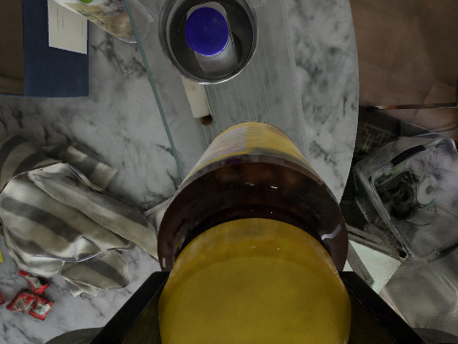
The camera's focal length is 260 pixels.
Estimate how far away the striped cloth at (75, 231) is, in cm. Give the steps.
True size ≈ 29.6 cm
Edge pixels: (11, 133), (113, 288)
Size in the image = sqrt((113 - 11)^2 + (288 - 133)^2) = 186 px
Distance from the camera = focal length * true size / size in the image = 260 * 29.6 / 186 = 41.4 cm
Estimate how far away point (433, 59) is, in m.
1.059
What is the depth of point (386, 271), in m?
1.047
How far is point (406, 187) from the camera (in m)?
1.163
